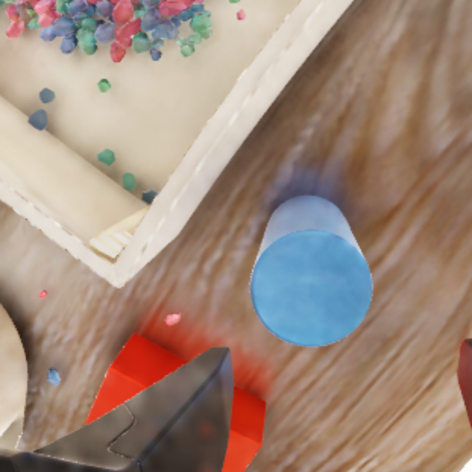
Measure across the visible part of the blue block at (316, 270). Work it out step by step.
True size ≈ 2.8 cm
Edges: (252, 270), (370, 270)
Size in the image = 370 - 252 = 118 px
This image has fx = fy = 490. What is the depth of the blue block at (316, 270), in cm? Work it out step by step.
Depth = focal length × true size / size in the image = 490 × 2.8 / 118 = 11.6 cm
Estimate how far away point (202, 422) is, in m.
0.080
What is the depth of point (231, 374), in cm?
10.5
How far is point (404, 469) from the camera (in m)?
0.205
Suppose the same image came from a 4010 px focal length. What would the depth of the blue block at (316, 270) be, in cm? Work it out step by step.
Depth = focal length × true size / size in the image = 4010 × 2.8 / 118 = 95.2 cm
